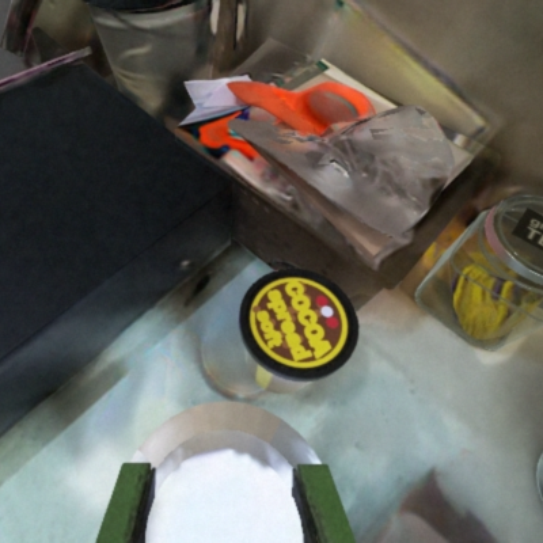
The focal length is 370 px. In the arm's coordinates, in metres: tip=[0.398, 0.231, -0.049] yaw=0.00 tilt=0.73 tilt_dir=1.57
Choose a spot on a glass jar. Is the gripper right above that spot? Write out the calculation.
Glass jar: at (464, 291)
Going straight down, the gripper lands at: (223, 501)
Offset right in the image ≈ 0.241 m
Offset up in the image ≈ 0.172 m
Image right, in the arm's axes = (cos(yaw), sin(yaw)) = (cos(0.00), sin(0.00)) = (1.000, 0.000)
Image up, in the arm's axes = (-sin(yaw), cos(yaw)) = (0.000, 1.000)
Move = offset right × image right + offset up × image up = 0.241 × (1.000, 0.000) + 0.172 × (0.000, 1.000) = (0.241, 0.172) m
New position = tip + move = (0.398, 0.231) + (0.241, 0.172) = (0.639, 0.403) m
Length of the move = √(0.241² + 0.172²) = 0.296 m
Lined up (within 0.02 m)? 0.296 ≥ 0.02, so no
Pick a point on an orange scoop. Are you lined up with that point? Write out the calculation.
Orange scoop: at (277, 101)
Going straight down, the gripper lands at: (223, 501)
Offset right in the image ≈ 0.058 m
Offset up in the image ≈ 0.343 m
Image right, in the arm's axes = (cos(yaw), sin(yaw)) = (cos(0.00), sin(0.00)) = (1.000, 0.000)
Image up, in the arm's axes = (-sin(yaw), cos(yaw)) = (0.000, 1.000)
Move = offset right × image right + offset up × image up = 0.058 × (1.000, 0.000) + 0.343 × (0.000, 1.000) = (0.058, 0.343) m
New position = tip + move = (0.398, 0.231) + (0.058, 0.343) = (0.456, 0.574) m
Length of the move = √(0.058² + 0.343²) = 0.348 m
Lined up (within 0.02 m)? 0.348 ≥ 0.02, so no
